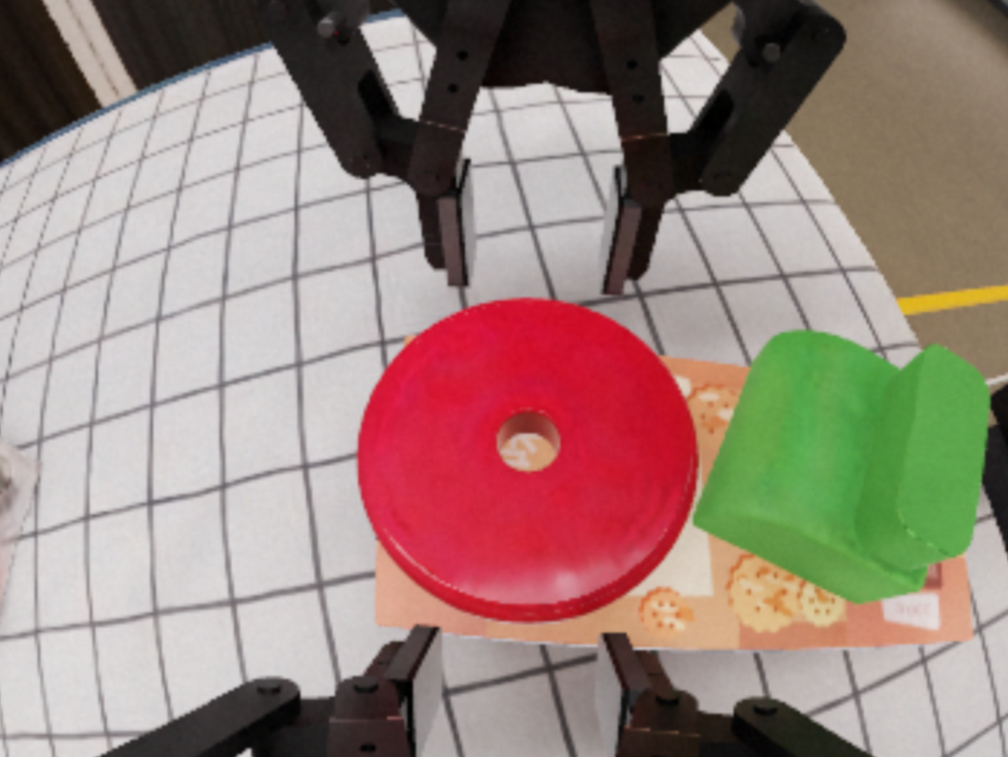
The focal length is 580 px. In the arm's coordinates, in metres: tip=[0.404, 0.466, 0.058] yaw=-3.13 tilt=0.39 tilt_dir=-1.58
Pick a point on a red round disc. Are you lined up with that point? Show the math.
Red round disc: pixel (593, 509)
Spot straight below the gripper: (519, 665)
Gap right in the picture ≈ 0.018 m
Gap up in the picture ≈ 0.043 m
Picture right, in the arm's axes = (cos(yaw), sin(yaw)) = (cos(-3.13), sin(-3.13)) = (-1.000, -0.012)
Picture up, in the arm's axes = (-sin(yaw), cos(yaw)) = (0.012, -1.000)
Move = gap right * picture right + gap up * picture up = 0.018 * (-1.000, -0.012) + 0.043 * (0.012, -1.000) = (-0.017, -0.043) m
New position = tip + move = (0.404, 0.466) + (-0.017, -0.043) = (0.387, 0.423) m
Length of the move = sqrt((-0.017)^2 + (-0.043)^2) = 0.046 m
Lined up (within 0.02 m)? 0.046 >= 0.02, so no
